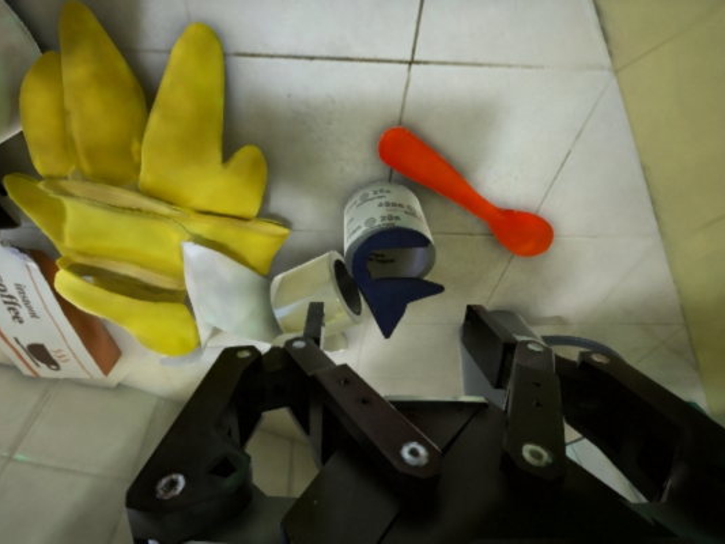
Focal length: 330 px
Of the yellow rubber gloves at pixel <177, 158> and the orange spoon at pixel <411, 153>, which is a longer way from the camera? the orange spoon
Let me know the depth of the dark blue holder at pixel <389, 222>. roughly 7.2 in
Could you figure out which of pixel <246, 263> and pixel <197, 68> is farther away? pixel <246, 263>
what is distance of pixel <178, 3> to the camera roughly 5.7 in
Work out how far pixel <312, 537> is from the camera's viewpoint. roughly 2.4 in
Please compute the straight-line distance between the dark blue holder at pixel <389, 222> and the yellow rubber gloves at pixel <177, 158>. roughly 4.4 in
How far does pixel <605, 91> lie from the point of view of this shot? roughly 7.7 in
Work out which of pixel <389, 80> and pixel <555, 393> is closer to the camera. pixel <555, 393>
